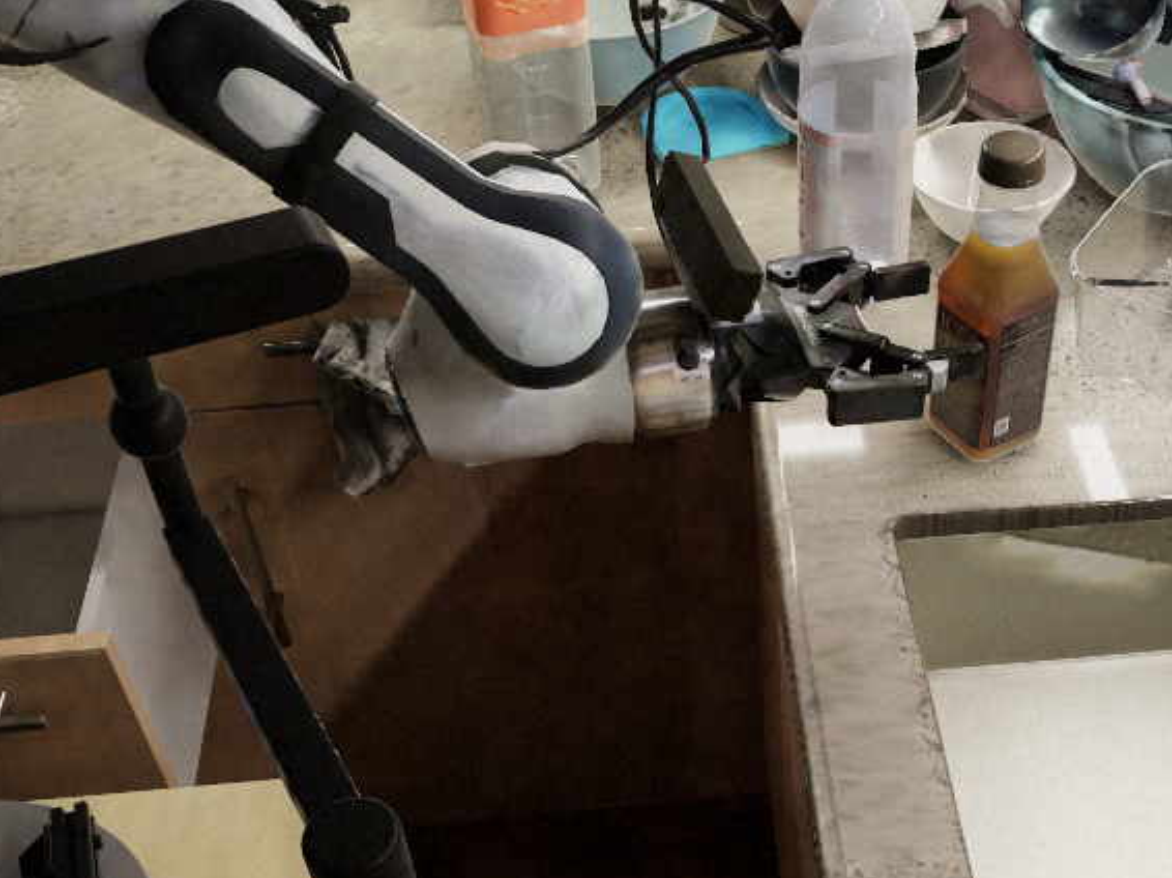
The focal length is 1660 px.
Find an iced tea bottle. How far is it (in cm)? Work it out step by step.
Position in the image: (1013, 301)
Endpoints: (936, 312), (1055, 329)
Apparent span = √((1055 - 936)² + (329 - 312)²) = 120 px
Real span ≈ 7.6 cm
Distance from the camera = focal length · real span / apparent span = 1660 · 7.6 / 120 = 105.1 cm
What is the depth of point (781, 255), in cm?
127.1
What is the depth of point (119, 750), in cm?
129.0
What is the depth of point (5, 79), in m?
1.447
